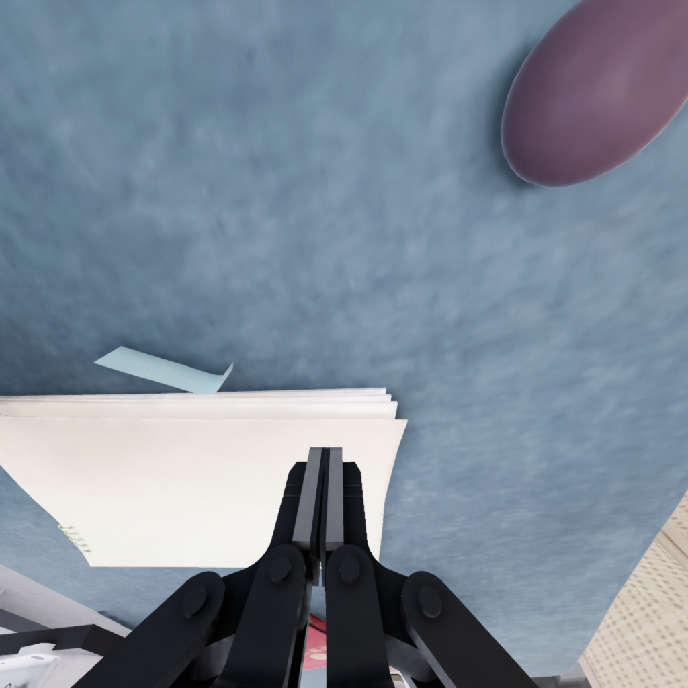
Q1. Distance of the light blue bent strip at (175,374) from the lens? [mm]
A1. 145 mm.

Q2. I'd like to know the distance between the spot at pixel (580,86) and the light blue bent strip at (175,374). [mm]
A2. 200 mm.

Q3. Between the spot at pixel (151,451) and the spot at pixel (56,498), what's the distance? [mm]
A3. 121 mm.

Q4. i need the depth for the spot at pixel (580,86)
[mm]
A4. 66 mm.

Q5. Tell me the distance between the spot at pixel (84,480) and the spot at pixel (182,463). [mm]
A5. 83 mm.

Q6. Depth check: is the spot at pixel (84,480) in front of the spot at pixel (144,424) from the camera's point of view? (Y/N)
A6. N.

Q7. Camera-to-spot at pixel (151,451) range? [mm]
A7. 172 mm.

